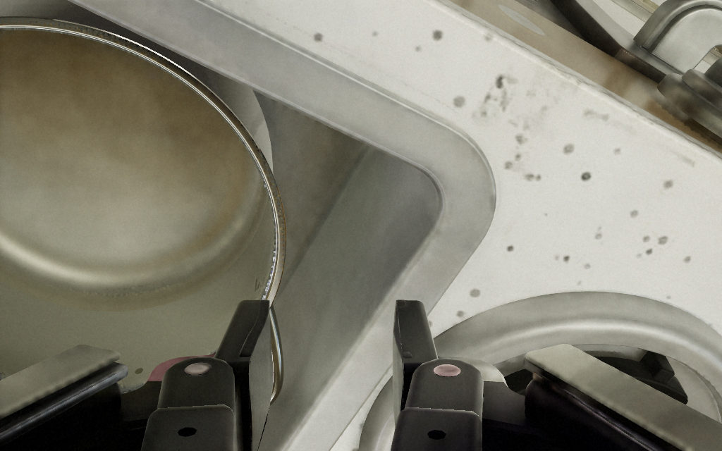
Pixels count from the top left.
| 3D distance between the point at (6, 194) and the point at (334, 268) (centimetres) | 12.1 |
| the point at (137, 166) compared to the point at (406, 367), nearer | point at (406, 367) |
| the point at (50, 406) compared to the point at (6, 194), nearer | point at (50, 406) |
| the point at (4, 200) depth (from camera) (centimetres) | 29.4 |
